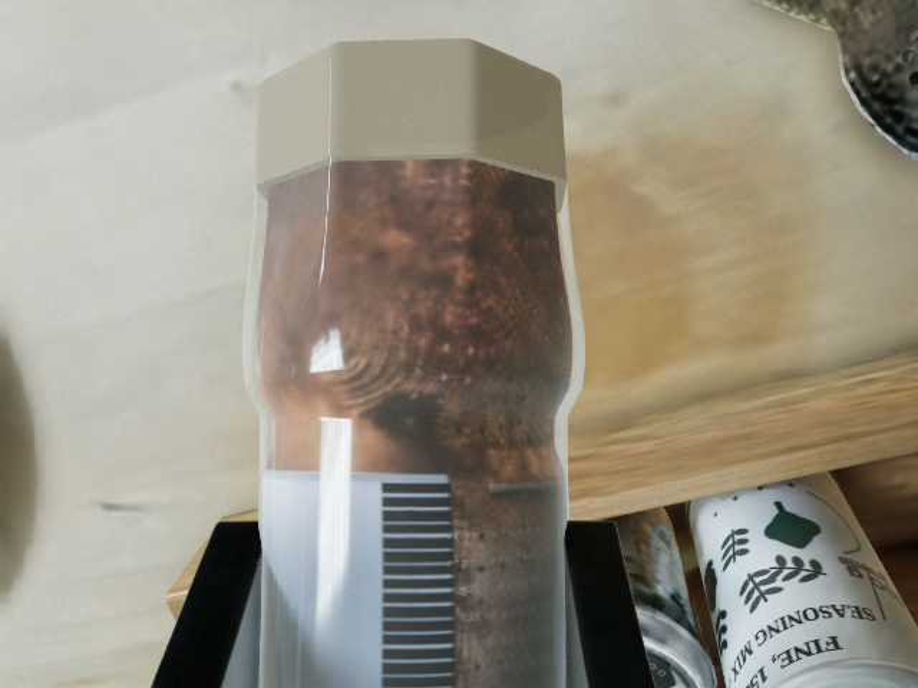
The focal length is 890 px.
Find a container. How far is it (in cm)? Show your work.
Position in the image: (462, 404)
Endpoints: (242, 363), (584, 363)
Apparent size = 584 - 242 = 342 px
Real size ≈ 4.2 cm
Depth = focal length × real size / apparent size = 890 × 4.2 / 342 = 10.9 cm
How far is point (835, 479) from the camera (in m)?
0.291
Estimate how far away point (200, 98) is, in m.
0.288
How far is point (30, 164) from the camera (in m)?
0.303
